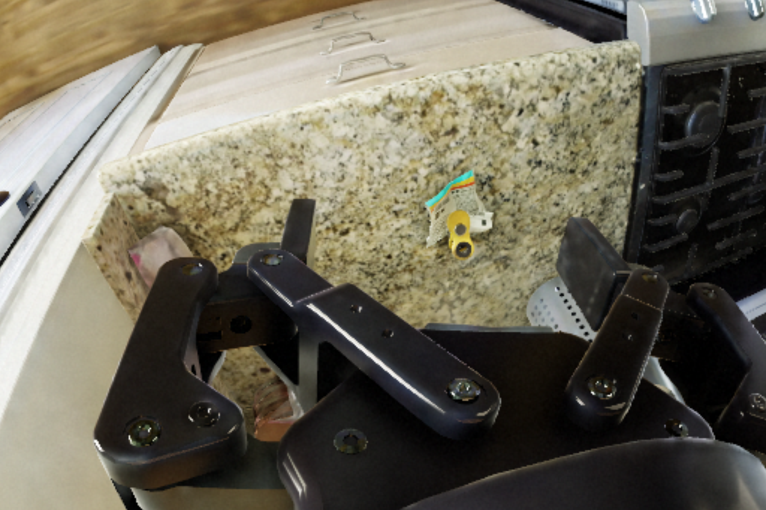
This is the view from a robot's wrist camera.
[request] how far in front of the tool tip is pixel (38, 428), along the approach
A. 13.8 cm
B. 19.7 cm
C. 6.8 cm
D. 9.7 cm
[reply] C.
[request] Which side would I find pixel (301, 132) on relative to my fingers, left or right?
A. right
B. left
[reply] B.
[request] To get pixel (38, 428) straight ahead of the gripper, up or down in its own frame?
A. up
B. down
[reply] B.
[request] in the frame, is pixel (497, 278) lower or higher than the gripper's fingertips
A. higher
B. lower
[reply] B.
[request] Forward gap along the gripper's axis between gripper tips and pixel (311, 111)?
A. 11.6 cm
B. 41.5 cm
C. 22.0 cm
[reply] B.
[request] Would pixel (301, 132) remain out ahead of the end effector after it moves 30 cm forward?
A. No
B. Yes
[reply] B.
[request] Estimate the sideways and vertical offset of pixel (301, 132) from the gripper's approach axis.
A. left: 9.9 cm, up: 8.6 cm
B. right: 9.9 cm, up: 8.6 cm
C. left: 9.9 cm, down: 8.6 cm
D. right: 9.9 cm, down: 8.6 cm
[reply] C.
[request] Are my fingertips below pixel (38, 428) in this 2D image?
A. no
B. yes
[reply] A.
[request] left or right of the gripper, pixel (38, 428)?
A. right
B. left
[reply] B.
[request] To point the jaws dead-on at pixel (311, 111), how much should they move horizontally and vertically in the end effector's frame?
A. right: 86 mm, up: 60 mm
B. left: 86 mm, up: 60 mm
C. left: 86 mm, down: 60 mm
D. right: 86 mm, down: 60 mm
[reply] C.
